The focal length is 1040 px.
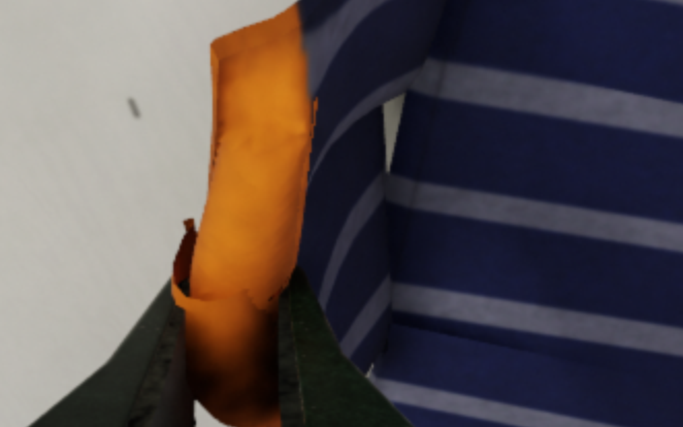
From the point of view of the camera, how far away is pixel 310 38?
143 mm

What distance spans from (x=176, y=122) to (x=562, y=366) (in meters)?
0.103

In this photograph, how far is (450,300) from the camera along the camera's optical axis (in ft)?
0.761

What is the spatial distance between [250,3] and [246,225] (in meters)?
0.093

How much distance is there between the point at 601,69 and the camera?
20.4cm

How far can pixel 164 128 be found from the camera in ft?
0.778

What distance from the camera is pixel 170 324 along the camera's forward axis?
13.4 centimetres

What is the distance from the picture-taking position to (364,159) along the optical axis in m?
0.206

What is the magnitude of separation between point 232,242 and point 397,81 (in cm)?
7.1

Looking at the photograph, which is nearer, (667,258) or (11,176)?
(667,258)

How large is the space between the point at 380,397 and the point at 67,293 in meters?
0.169

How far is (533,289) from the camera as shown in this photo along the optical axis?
23.0 cm

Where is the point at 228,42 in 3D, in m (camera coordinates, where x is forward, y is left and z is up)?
(0.139, 0.015, 0.023)

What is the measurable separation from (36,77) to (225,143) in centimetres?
11.0

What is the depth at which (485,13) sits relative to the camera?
0.653ft

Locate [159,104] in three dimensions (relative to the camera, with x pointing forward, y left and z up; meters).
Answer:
(0.234, 0.041, 0.025)

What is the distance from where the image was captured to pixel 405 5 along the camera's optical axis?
7.24 inches

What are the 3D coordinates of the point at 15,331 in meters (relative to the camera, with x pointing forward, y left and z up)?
(0.277, 0.088, -0.032)

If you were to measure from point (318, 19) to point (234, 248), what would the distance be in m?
0.034
